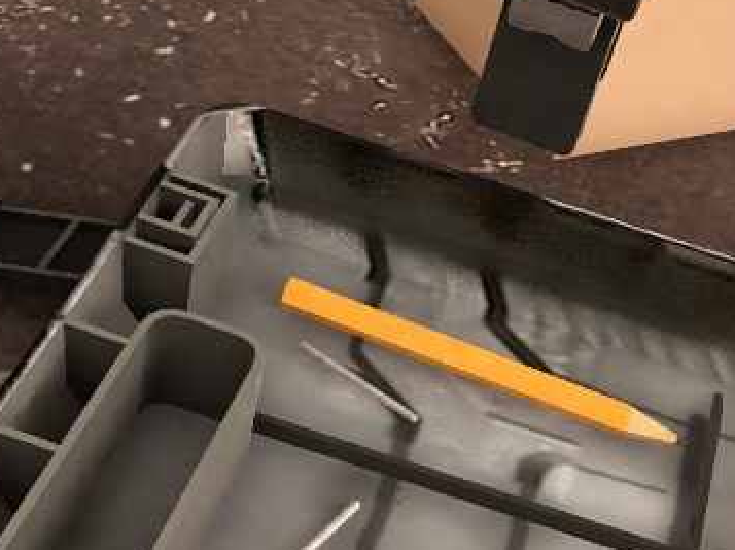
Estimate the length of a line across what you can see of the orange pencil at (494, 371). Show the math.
True size ≈ 10.3 cm
Edges: (284, 291), (687, 444)
Size in pixels = √((687 − 284)² + (444 − 291)²) = 431 px
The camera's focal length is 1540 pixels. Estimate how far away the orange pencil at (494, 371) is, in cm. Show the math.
Depth = focal length × true size ÷ size in pixels = 1540 × 10.3 ÷ 431 = 36.8 cm
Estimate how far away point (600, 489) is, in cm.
35.4
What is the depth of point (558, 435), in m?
0.364
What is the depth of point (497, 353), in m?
0.381
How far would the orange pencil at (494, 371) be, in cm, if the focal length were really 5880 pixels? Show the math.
Depth = focal length × true size ÷ size in pixels = 5880 × 10.3 ÷ 431 = 140.5 cm
